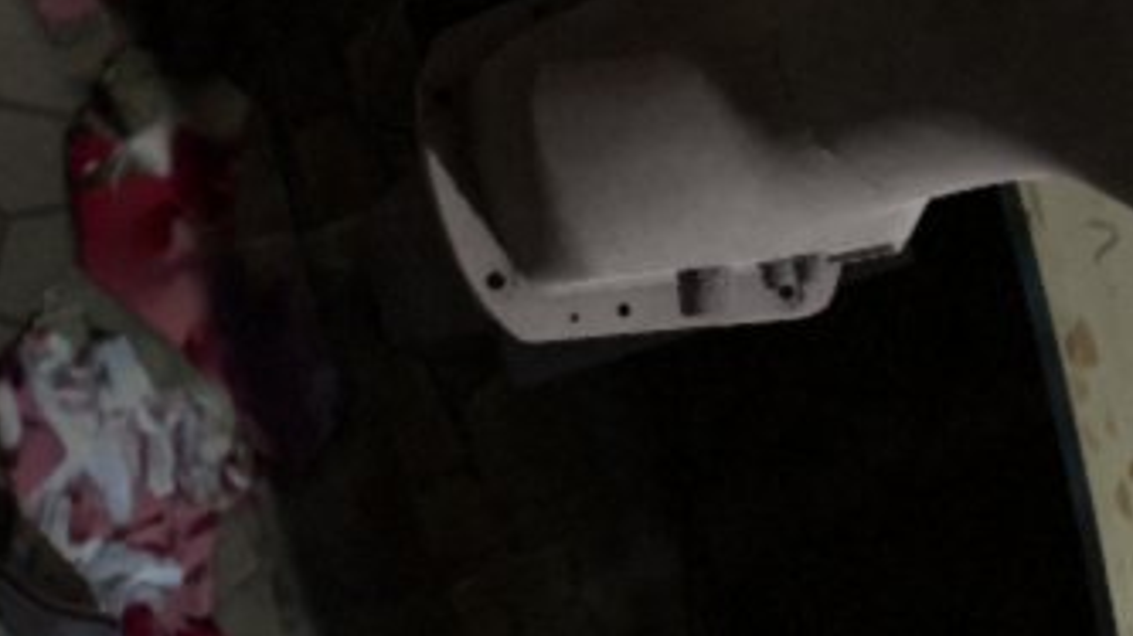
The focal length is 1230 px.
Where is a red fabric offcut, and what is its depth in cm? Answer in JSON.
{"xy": [188, 195], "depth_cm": 131.0}
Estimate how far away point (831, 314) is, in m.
1.554
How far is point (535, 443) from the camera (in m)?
1.436
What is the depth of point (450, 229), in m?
0.506
